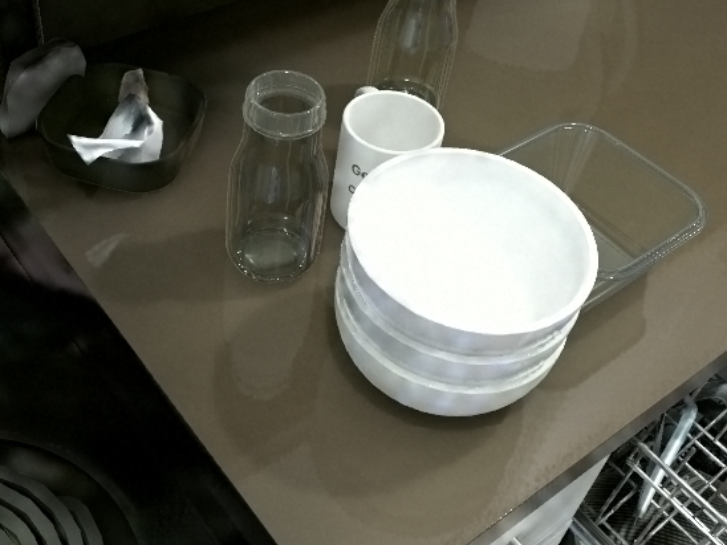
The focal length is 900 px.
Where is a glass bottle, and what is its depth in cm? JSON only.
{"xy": [275, 130], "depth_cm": 61.3}
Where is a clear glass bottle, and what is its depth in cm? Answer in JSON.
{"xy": [421, 39], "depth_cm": 79.6}
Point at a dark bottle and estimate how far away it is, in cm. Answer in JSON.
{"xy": [1, 13], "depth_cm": 80.0}
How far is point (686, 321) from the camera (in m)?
0.719
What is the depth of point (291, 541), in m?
0.567
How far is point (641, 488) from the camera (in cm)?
90.9
